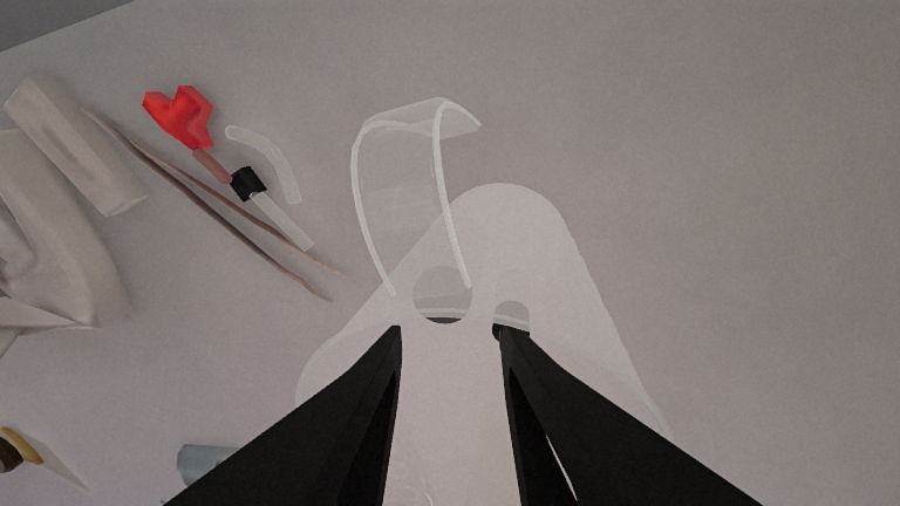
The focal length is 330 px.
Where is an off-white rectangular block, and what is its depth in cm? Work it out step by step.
Position in the image: (46, 117)
Endpoints: (56, 165), (97, 127)
Size in pixels = sqrt((97 - 56)^2 + (165 - 127)^2) = 56 px
True size ≈ 3.6 cm
Depth = focal length * true size / size in pixels = 330 * 3.6 / 56 = 21.2 cm
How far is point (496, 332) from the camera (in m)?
0.162
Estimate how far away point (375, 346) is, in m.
0.094
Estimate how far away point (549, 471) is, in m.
0.086
